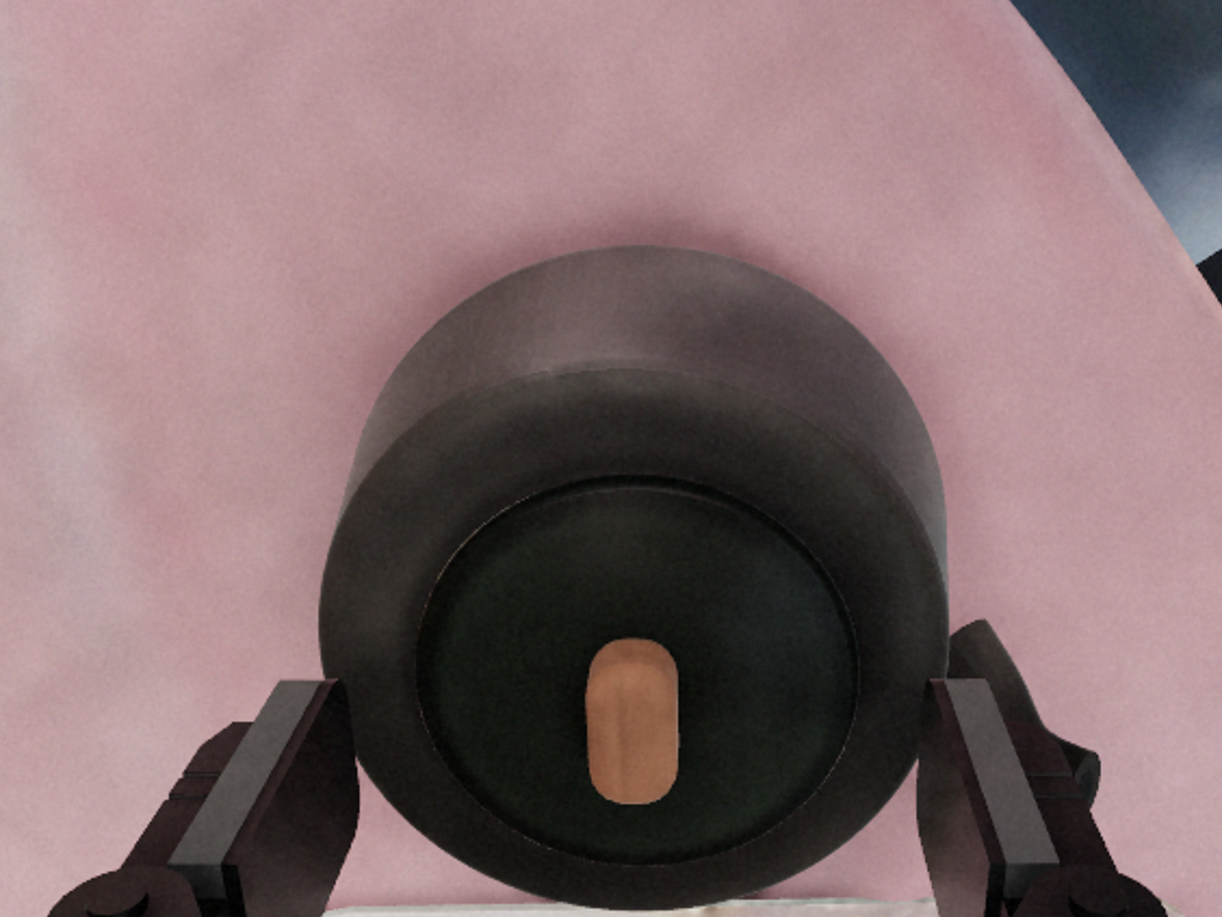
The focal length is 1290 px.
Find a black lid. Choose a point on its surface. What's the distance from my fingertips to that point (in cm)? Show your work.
Where the fingertips would meet: pixel (637, 741), depth ≈ 15.9 cm
Black lid: pixel (555, 653), depth ≈ 16.7 cm
Ahead = object depth − fingertip depth = 16.7 − 15.9 = 0.8 cm
Right of the fingertips ≈ -1.1 cm
Down from the fingertips ≈ -1.0 cm
Straight-line distance = √(ahead² + right² + down²) = √(0.8² + (-1.1)² + (-1.0)²) = 1.7 cm
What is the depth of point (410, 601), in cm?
17.2
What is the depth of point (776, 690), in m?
0.170
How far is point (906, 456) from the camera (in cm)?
18.2
